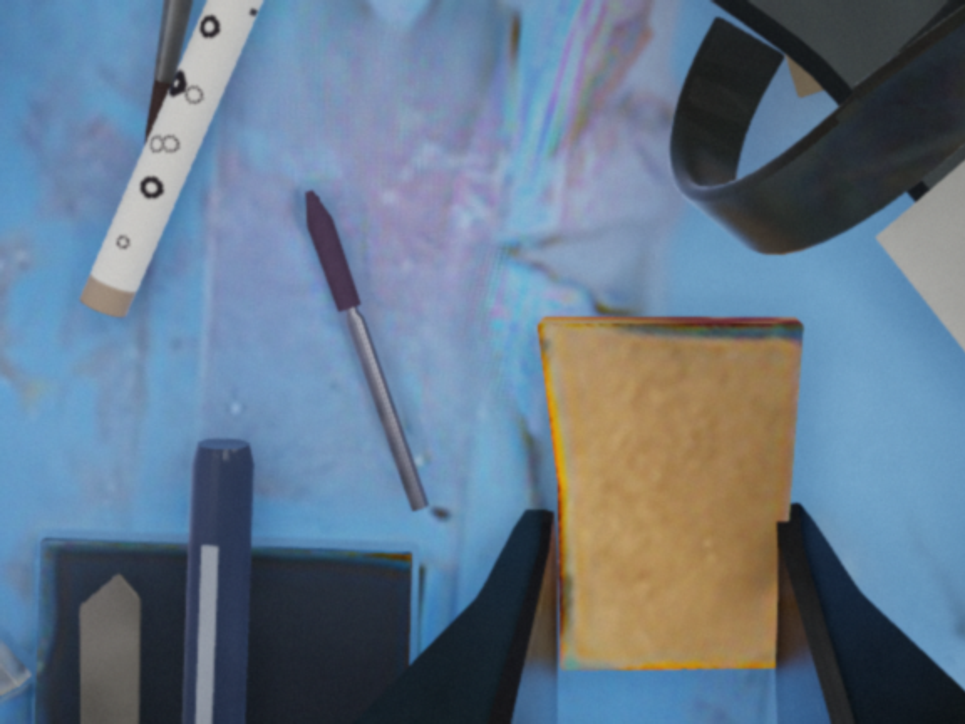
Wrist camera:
Distance of the long white strip at (148, 181) from the gripper fingertips? Measure in centimeters. Round it. Answer in JSON. Answer: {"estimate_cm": 10}
